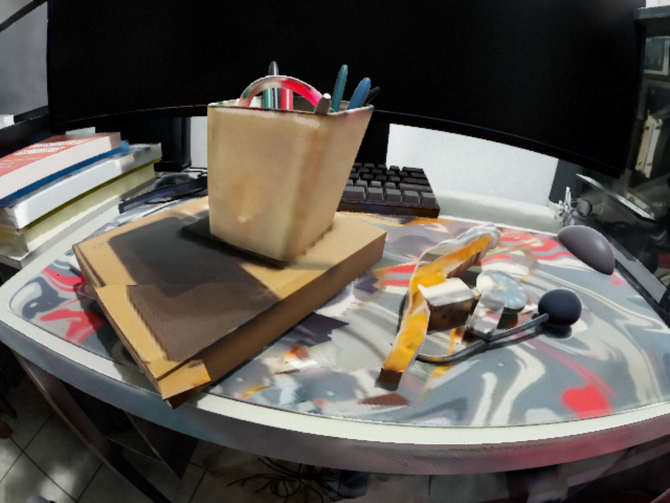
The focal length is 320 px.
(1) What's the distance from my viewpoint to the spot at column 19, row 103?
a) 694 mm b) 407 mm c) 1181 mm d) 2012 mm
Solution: b
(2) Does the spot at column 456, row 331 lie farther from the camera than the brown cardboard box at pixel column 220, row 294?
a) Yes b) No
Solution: a
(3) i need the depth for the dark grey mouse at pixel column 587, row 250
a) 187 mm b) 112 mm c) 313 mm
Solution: c
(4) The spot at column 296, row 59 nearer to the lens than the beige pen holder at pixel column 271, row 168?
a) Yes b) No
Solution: b
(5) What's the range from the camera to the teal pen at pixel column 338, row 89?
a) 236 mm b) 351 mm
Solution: a
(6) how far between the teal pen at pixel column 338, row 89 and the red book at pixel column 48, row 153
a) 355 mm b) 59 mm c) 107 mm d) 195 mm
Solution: a
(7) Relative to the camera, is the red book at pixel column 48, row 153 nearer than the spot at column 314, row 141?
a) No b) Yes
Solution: a
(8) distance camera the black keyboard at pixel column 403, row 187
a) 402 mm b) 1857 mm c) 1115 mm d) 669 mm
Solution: a
